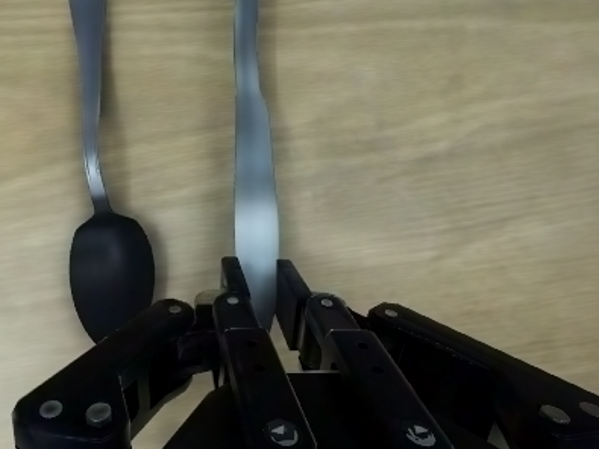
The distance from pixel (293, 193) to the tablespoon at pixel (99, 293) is 11 centimetres.
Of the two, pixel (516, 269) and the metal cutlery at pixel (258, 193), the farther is pixel (516, 269).
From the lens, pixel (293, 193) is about 21 centimetres away.
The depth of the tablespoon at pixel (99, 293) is 17 centimetres.
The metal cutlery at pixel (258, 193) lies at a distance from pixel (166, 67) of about 9 centimetres.
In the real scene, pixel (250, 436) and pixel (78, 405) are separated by 4 centimetres, point to point.
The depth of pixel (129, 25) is 20 centimetres.
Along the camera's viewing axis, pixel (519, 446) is 10 centimetres out.
